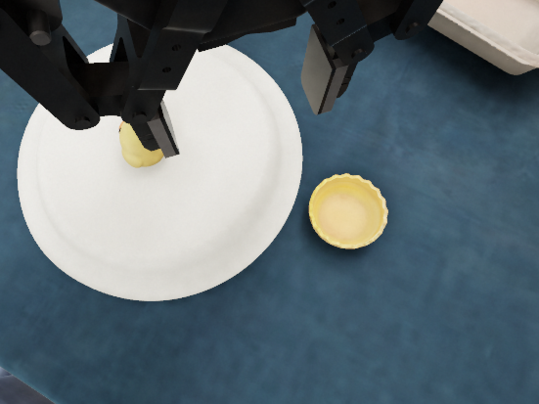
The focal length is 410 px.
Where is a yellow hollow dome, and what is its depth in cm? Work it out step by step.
Pixel: (339, 199)
Edge pixels: (309, 210), (388, 210)
Span in the image = 388 - 309 = 79 px
True span ~ 4.7 cm
Distance from the camera = focal length * true span / span in the image = 410 * 4.7 / 79 = 24.4 cm
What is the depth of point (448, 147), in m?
0.28
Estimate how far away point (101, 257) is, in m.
0.26
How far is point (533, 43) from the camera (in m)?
0.30
